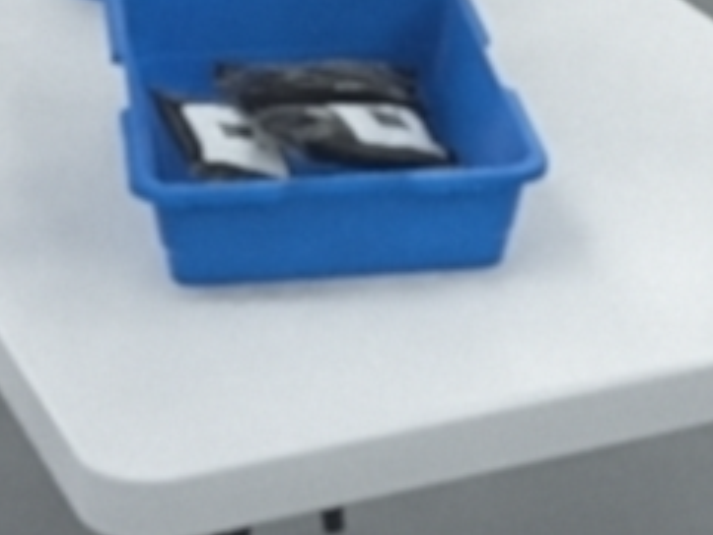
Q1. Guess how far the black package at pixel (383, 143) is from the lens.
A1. Approximately 1.59 m

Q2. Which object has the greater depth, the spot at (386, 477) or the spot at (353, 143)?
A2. The spot at (353, 143)

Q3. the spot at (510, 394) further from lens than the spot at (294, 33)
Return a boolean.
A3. False

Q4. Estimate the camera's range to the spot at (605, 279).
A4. Approximately 1.50 m

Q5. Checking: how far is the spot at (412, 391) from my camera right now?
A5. Approximately 1.39 m

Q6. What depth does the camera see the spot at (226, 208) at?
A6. Approximately 1.46 m

